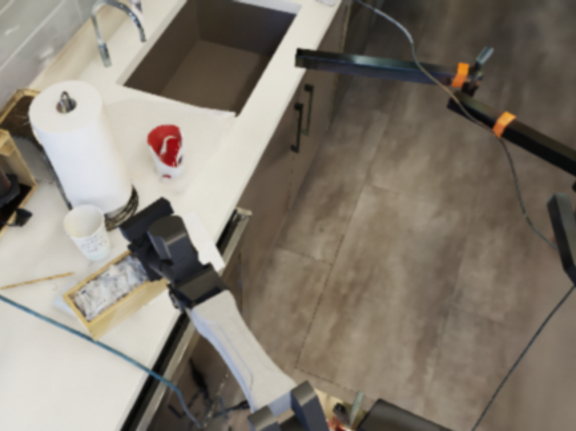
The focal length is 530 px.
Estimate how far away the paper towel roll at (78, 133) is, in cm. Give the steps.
Actual size ~ 30.2 cm
Opposite edges: (54, 83), (115, 209)
Size in pixels = sqrt((115 - 54)**2 + (209 - 83)**2) = 140 px
Distance = focal length * actual size / size in pixels = 530 * 30.2 / 140 = 114.3 cm
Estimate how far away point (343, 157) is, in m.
2.444
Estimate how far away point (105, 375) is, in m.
1.062
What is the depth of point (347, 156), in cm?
244.7
